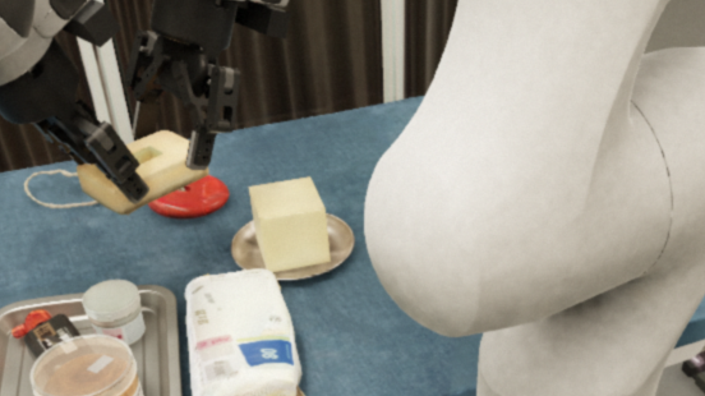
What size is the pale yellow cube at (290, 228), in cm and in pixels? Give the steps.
Real size ≈ 9.9 cm
Edge pixels: (283, 181), (297, 268)
Size in the image = √((297 − 283)² + (268 − 181)²) = 88 px
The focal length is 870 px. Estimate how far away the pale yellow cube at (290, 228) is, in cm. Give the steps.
Depth = focal length × real size ÷ size in the image = 870 × 9.9 ÷ 88 = 97.9 cm
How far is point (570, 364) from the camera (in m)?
0.491
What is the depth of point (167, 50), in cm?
83.7
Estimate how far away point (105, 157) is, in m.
0.747
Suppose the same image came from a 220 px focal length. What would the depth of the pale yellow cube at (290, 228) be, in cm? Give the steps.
Depth = focal length × real size ÷ size in the image = 220 × 9.9 ÷ 88 = 24.8 cm
